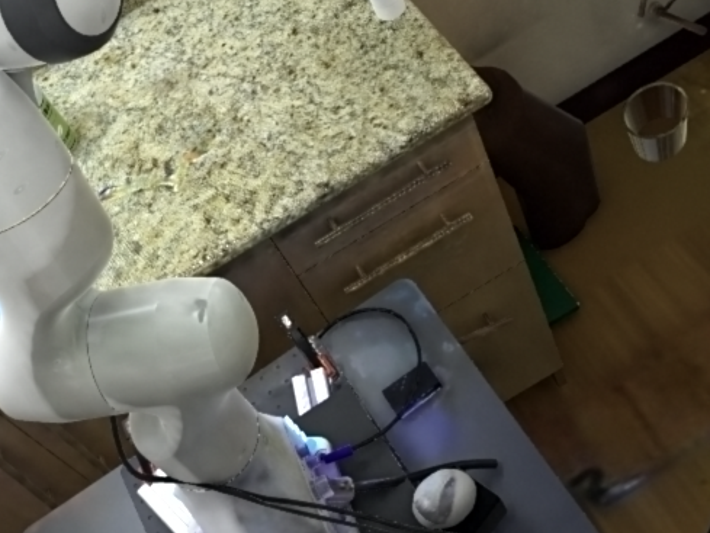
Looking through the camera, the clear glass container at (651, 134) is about 2.32 meters away.
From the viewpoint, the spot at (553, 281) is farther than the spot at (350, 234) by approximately 0.71 meters.
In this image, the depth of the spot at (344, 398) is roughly 1.22 meters.
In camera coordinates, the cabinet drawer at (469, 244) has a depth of 1.60 meters.
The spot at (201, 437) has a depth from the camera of 0.97 meters.
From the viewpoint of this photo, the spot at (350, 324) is 1.35 meters away.
